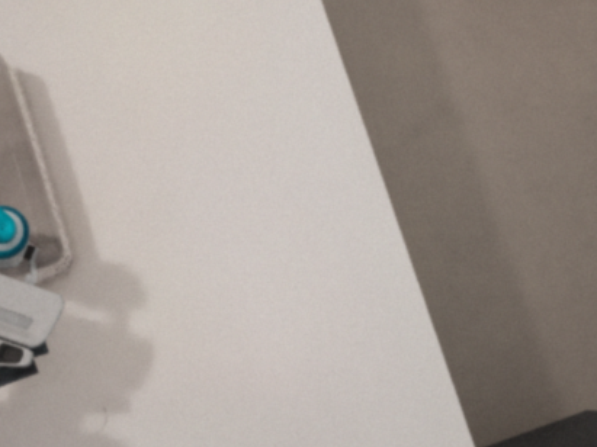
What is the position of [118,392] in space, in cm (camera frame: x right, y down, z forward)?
(-26.7, 25.0, 169.1)

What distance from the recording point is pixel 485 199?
2.695 metres

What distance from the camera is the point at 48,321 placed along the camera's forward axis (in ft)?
4.606

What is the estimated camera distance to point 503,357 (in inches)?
104.63

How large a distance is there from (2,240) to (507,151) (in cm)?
165.2

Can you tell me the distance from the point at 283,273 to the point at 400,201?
0.915 meters

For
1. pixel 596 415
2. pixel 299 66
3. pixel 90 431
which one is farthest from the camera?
pixel 596 415

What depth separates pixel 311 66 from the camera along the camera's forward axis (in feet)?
5.992

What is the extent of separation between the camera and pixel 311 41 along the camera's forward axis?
1.831 meters

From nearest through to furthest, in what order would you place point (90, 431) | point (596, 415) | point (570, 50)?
point (90, 431), point (596, 415), point (570, 50)

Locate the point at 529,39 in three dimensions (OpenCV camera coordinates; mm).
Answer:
(562, -447, 2774)

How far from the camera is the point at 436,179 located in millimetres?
2671

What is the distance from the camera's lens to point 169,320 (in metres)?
1.722

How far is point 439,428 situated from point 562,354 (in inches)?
38.42

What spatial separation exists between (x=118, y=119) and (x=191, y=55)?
15.4 cm

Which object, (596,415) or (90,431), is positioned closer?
(90,431)

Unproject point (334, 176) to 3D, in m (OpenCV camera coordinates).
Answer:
(0.058, -0.075, 1.813)

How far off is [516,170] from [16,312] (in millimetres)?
1599

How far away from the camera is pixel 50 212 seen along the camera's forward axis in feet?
5.147

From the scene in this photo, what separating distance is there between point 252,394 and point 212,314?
5.33 inches

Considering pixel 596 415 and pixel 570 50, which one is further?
pixel 570 50

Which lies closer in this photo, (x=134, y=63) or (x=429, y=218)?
(x=134, y=63)

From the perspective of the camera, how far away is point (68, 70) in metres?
1.730
